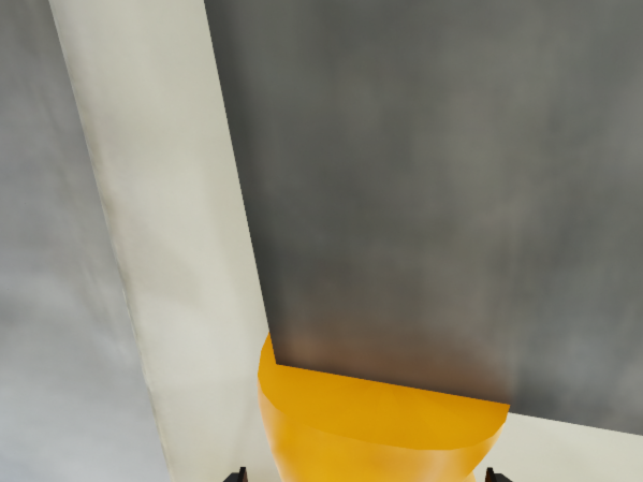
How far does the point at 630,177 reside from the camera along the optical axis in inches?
2.67

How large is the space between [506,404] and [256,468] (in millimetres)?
90

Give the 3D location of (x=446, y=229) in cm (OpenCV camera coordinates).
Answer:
(0.9, -0.1, 7.8)

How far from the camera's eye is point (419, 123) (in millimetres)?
68

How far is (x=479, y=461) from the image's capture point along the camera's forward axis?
107 mm

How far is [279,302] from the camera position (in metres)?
0.094

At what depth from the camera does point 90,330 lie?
0.812 feet

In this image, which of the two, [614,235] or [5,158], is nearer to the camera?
[614,235]

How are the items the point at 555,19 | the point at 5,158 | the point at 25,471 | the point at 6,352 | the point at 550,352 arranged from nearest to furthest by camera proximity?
the point at 555,19, the point at 550,352, the point at 5,158, the point at 6,352, the point at 25,471

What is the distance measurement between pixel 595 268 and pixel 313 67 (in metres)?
0.028

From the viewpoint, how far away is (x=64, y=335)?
25.4 centimetres

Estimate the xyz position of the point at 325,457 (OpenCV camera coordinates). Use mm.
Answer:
(0, 23, 108)

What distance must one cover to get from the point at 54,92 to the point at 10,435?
0.208 meters

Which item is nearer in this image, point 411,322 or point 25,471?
point 411,322

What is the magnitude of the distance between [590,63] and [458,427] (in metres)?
0.051

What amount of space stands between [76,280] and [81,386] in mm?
69

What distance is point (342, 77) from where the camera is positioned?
0.065 metres

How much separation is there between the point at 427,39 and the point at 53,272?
0.576ft

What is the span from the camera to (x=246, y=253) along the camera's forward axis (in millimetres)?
126

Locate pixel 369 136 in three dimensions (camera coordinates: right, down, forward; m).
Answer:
(0.003, -0.007, 0.070)

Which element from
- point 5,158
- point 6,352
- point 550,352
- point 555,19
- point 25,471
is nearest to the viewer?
point 555,19

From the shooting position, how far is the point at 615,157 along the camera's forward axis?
6.6cm

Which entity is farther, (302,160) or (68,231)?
(68,231)
